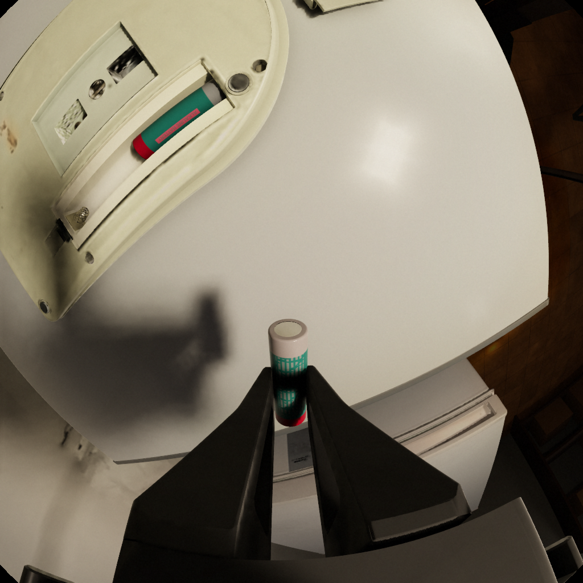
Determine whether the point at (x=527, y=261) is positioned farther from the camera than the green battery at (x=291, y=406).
yes
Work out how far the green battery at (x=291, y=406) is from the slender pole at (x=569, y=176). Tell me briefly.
Straight line: 323 millimeters.
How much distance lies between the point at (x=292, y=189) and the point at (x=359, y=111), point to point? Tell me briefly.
Best guess: 59 millimeters.
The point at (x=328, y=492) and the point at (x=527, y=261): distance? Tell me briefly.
Roughly 223 millimeters in a straight line.
